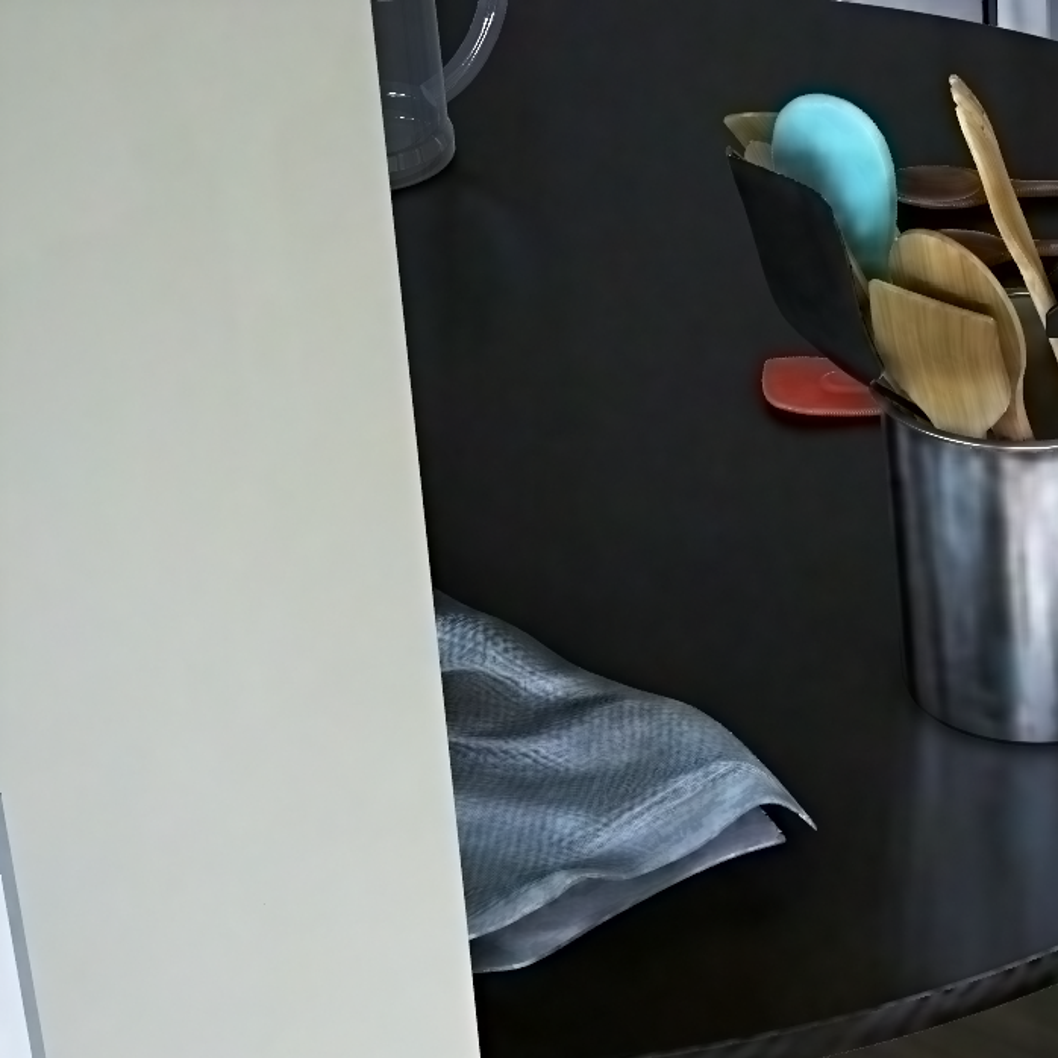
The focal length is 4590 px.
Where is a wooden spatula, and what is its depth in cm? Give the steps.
Position in the image: (975, 388)
Opposite edges: (876, 343), (1010, 387)
Size in the image = √((1010 − 876)² + (387 − 343)²) = 141 px
Physical size ≈ 6.0 cm
Distance = focal length × physical size ÷ size in the image = 4590 × 6.0 ÷ 141 = 195.3 cm
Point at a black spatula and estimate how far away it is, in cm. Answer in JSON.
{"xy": [817, 266], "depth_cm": 190.8}
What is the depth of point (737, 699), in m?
2.082
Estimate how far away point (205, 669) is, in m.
1.040
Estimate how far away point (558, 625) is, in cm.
214.3
